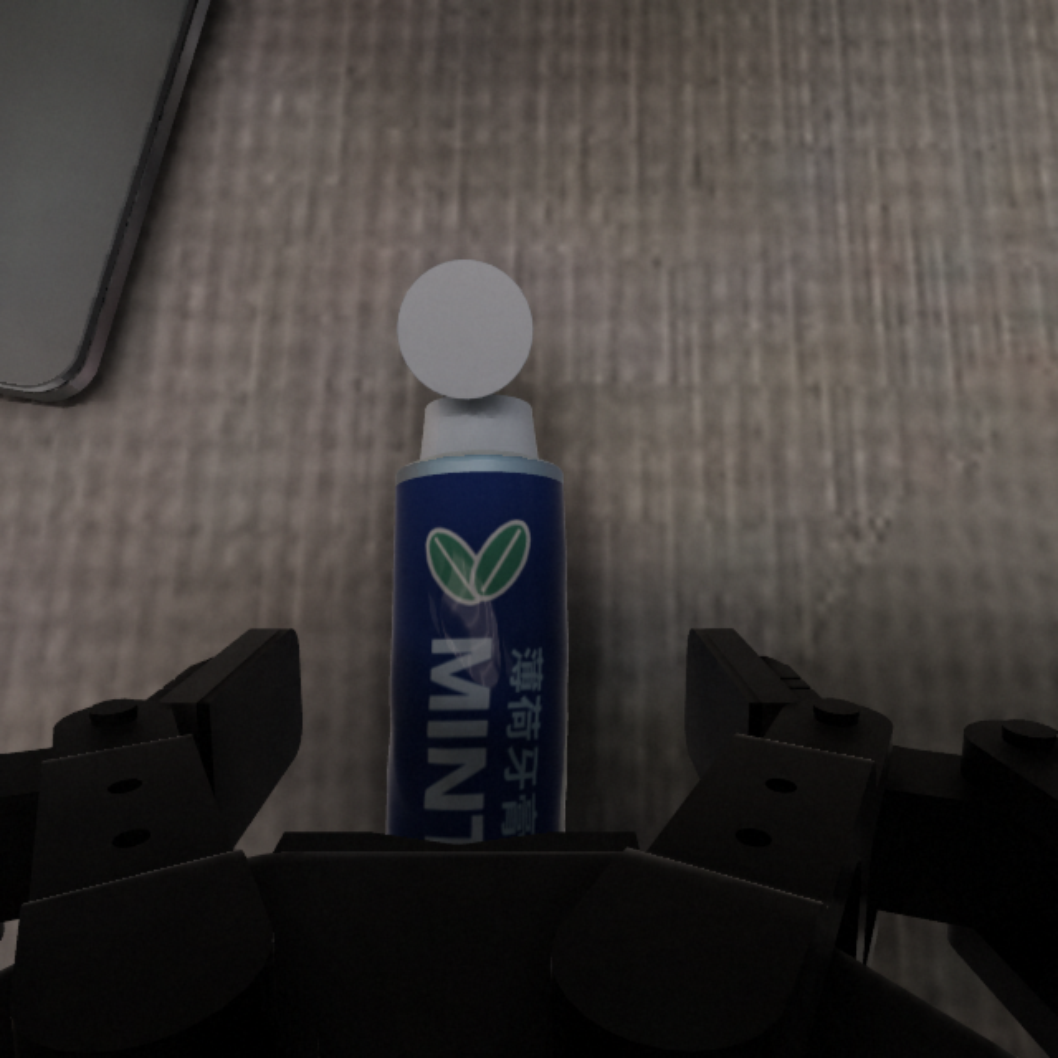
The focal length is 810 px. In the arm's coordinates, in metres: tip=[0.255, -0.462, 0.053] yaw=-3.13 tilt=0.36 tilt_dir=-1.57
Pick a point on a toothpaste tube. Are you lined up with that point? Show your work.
Toothpaste tube: pixel (478, 680)
Going straight down, the gripper lands at: (496, 686)
Error right in the picture ~ -0.003 m
Error up in the picture ~ 0.001 m
Picture right, in the arm's axes = (cos(yaw), sin(yaw)) = (cos(-3.13), sin(-3.13)) = (-1.000, -0.012)
Picture up, in the arm's axes = (-sin(yaw), cos(yaw)) = (0.012, -1.000)
Move = error right * picture right + error up * picture up = -0.003 * (-1.000, -0.012) + 0.001 * (0.012, -1.000) = (0.003, -0.001) m
New position = tip + move = (0.255, -0.462) + (0.003, -0.001) = (0.258, -0.463) m
Length of the move = sqrt(0.003**2 + (-0.001)**2) = 0.003 m
Lined up (within 0.02 m)? 0.003 < 0.02, so yes
